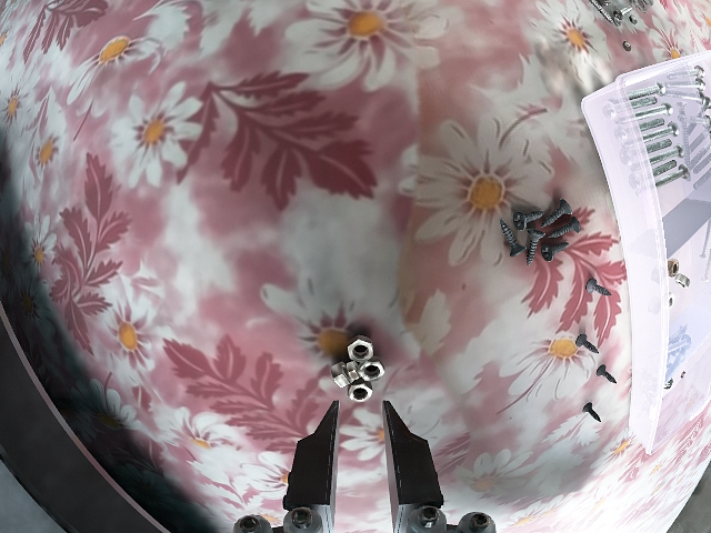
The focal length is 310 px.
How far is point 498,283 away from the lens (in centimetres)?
12.7

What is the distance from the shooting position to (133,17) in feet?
0.310

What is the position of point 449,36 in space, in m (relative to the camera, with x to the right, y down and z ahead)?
(0.040, -0.097, 0.102)

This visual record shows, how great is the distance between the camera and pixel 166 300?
12.9cm

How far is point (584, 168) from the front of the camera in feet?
0.374

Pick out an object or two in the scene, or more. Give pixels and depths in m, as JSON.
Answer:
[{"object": "hex nut", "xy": [362, 339], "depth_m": 0.128}]

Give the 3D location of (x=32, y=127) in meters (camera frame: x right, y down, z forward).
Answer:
(-0.202, -0.087, 0.104)

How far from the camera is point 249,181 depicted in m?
0.117

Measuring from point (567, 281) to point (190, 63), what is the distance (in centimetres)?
20.2

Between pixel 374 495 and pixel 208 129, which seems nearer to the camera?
pixel 208 129

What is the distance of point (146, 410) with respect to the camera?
146 millimetres

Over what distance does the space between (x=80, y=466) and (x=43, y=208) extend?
15.0 cm

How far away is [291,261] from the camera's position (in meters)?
0.125

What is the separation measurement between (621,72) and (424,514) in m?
0.214

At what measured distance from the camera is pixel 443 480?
15.7 cm

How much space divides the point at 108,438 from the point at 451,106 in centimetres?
29.9
